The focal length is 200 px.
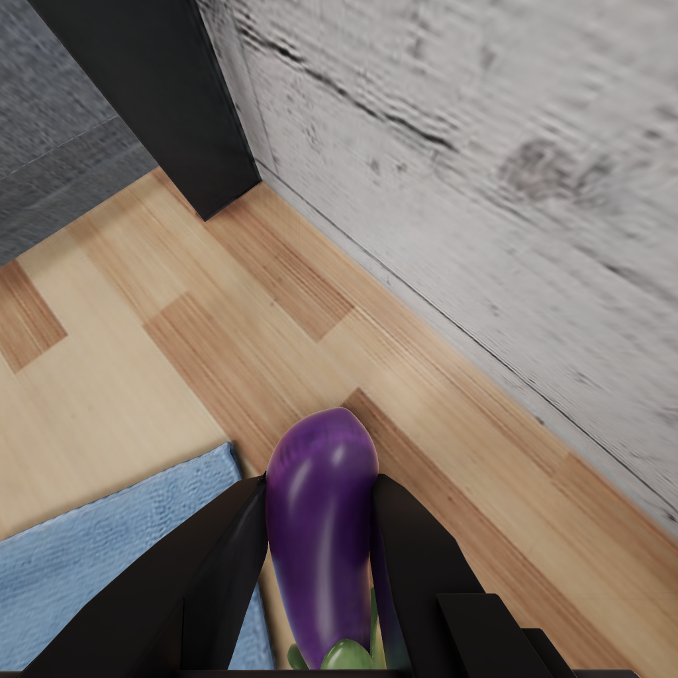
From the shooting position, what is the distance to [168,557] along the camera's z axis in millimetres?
38

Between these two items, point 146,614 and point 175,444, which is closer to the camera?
point 146,614

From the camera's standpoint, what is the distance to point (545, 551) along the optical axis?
86 millimetres

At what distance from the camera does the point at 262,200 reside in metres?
0.131

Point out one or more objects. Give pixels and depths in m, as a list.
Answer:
- purple toy eggplant (317, 457): 0.060 m

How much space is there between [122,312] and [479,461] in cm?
19.8

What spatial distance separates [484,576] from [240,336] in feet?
0.497

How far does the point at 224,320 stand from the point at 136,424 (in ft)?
0.208

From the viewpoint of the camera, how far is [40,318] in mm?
112

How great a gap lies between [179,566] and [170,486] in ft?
0.231

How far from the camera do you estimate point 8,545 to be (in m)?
0.083

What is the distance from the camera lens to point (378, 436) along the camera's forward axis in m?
0.097

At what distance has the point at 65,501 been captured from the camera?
0.091 metres

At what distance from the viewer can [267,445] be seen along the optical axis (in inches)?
3.79

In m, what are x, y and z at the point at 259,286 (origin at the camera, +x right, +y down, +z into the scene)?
(-0.045, -0.030, 0.116)

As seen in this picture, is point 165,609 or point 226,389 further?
point 226,389

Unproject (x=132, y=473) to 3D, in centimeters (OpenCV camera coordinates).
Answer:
(-9.5, 6.1, 9.4)

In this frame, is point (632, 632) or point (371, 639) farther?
point (632, 632)
